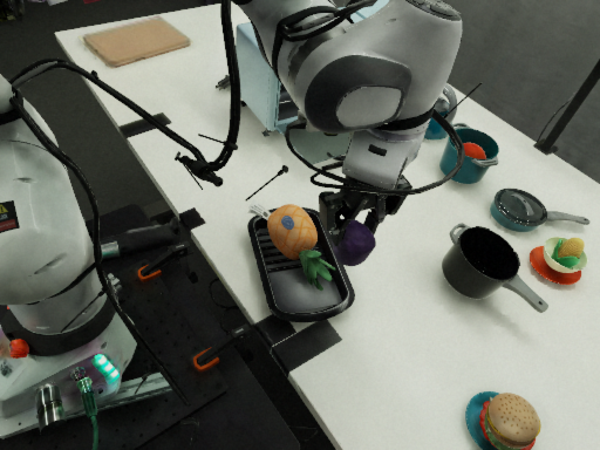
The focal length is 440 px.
Question: Say how far the toy hamburger seen at (513,422) is from the spot at (401,125).
Answer: 440 mm

Question: The toy hamburger seen at (513,422) or the lid seen at (518,202): which one is nearer the camera?
Answer: the toy hamburger

Question: In this image, is the brown rectangular slab seen at (131,36) over 730 mm away from the camera?
Answer: yes

